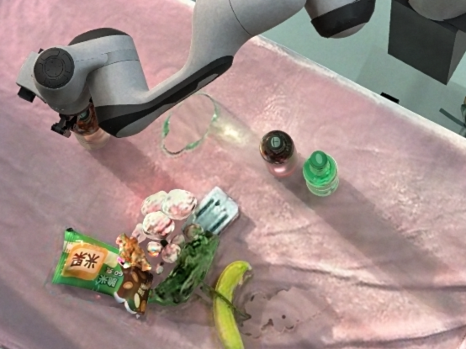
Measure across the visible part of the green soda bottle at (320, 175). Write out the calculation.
Actual span ≈ 6.2 cm
Edges: (304, 178), (338, 172)
Span in the image = √((338 − 304)² + (178 − 172)²) = 35 px
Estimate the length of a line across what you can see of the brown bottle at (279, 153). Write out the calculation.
Actual span ≈ 6.4 cm
Edges: (262, 159), (295, 148)
Span in the image = √((295 − 262)² + (159 − 148)²) = 35 px
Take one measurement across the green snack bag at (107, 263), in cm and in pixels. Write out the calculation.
Actual span ≈ 8.8 cm
Edges: (97, 291), (114, 247)
Span in the image = √((114 − 97)² + (291 − 247)²) = 47 px
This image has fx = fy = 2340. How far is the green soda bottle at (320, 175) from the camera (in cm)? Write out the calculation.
Distance from the camera = focal length × actual span / span in the image = 2340 × 6.2 / 35 = 414.5 cm
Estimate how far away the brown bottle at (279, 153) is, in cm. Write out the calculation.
Distance from the camera = focal length × actual span / span in the image = 2340 × 6.4 / 35 = 427.9 cm
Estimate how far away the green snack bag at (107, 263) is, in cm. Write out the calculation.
Distance from the camera = focal length × actual span / span in the image = 2340 × 8.8 / 47 = 438.1 cm
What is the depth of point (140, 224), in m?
4.342
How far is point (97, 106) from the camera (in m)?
3.901
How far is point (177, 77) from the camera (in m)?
3.858
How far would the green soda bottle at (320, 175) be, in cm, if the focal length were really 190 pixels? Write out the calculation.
Distance from the camera = focal length × actual span / span in the image = 190 × 6.2 / 35 = 33.7 cm
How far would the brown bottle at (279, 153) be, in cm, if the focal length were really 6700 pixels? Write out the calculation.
Distance from the camera = focal length × actual span / span in the image = 6700 × 6.4 / 35 = 1225.1 cm
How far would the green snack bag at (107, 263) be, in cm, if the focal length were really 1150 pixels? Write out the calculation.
Distance from the camera = focal length × actual span / span in the image = 1150 × 8.8 / 47 = 215.3 cm
